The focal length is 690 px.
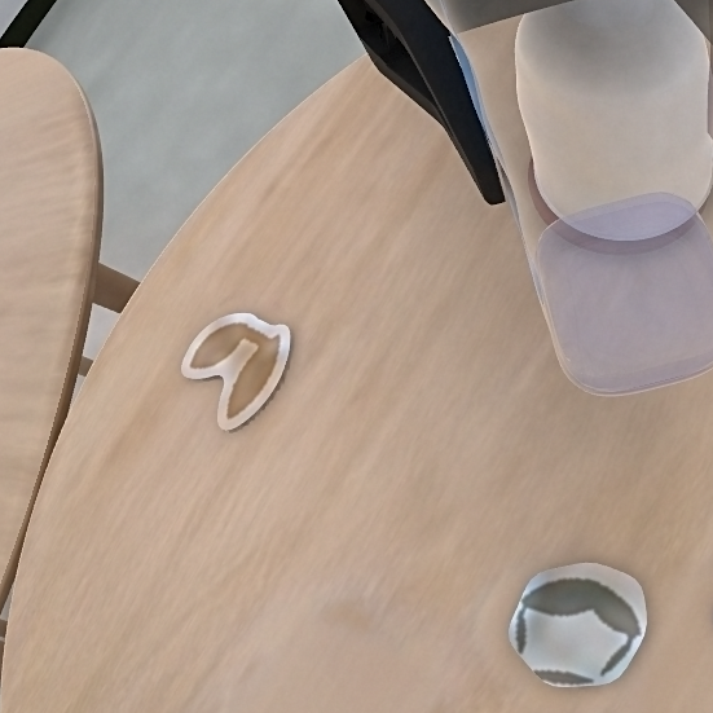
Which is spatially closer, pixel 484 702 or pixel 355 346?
pixel 484 702

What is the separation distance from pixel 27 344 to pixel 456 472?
0.983 feet

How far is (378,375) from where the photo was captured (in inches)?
12.50

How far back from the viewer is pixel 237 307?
1.196 feet

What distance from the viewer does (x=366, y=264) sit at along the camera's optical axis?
1.128 ft

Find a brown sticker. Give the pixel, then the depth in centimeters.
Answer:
[264, 352], 34.3 centimeters

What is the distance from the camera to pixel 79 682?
1.024 ft

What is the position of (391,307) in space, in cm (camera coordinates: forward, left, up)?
(32.9, -1.7, 2.4)

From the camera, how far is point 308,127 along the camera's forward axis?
398 millimetres

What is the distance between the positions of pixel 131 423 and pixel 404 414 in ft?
0.511

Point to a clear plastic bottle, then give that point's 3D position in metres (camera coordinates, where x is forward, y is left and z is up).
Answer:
(639, 67), at (0.076, -0.035, 0.036)

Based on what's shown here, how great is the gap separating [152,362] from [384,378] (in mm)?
139

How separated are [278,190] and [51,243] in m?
0.186

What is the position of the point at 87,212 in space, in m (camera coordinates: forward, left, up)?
(0.451, 0.188, 0.102)

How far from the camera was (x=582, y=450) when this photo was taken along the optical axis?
26.9cm

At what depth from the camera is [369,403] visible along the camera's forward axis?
1.030 feet

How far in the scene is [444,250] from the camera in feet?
1.083
